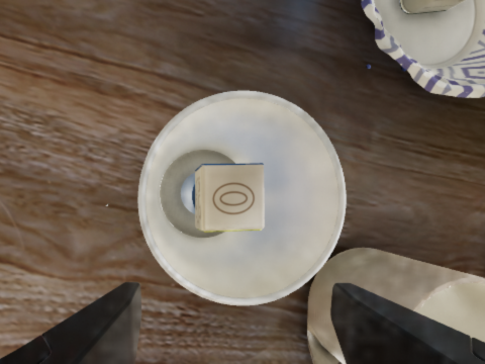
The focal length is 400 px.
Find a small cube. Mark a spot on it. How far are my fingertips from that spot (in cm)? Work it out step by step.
Where the fingertips would meet: at (235, 302), depth ~ 10.5 cm
Small cube: at (223, 190), depth ~ 18.0 cm
Forward = object depth - fingertip depth = 18.0 - 10.5 = 7.5 cm
Right of the fingertips ~ 0.3 cm
Down from the fingertips ~ -2.8 cm
Distance = sqrt(forward**2 + right**2 + down**2) = sqrt(7.5**2 + 0.3**2 + (-2.8)**2) = 8.0 cm
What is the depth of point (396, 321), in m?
0.077
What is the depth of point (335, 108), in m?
0.292
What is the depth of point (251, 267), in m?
0.200
